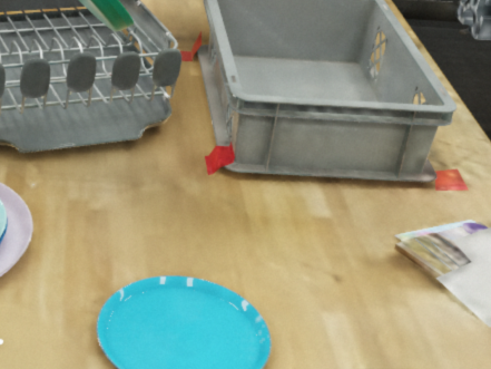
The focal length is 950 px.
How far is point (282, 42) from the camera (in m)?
1.570
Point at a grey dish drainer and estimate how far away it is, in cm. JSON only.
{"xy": [11, 78], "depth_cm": 138.2}
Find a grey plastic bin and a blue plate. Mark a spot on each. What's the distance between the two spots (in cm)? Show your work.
Grey plastic bin: pixel (257, 57), depth: about 158.0 cm
Blue plate: pixel (200, 319), depth: about 99.1 cm
Gap in the image plane: about 34.7 cm
Depth gap = 158.0 - 99.1 = 58.9 cm
Total distance = sqrt(gap in the image plane^2 + depth gap^2) = sqrt(34.7^2 + 58.9^2) = 68.4 cm
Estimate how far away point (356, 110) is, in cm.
122.0
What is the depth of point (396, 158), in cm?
126.3
